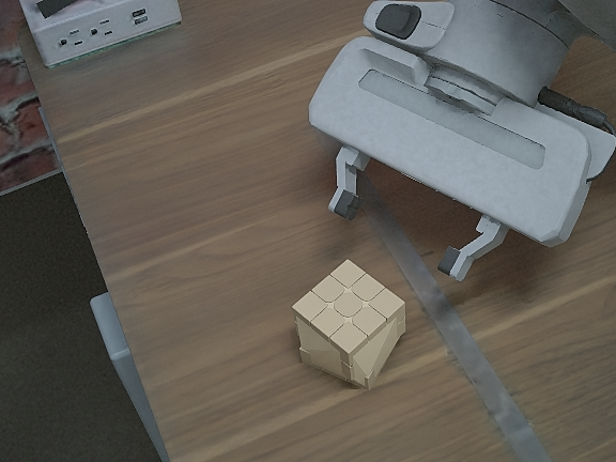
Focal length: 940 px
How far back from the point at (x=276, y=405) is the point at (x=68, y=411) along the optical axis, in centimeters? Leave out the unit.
100.6
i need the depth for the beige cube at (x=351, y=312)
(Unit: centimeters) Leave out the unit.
62.8
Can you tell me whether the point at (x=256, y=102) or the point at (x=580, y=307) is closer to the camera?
point at (x=580, y=307)
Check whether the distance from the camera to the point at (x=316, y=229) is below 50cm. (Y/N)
N
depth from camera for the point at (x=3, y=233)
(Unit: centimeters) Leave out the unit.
193.2
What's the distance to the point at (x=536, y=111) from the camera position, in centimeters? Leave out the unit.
59.4
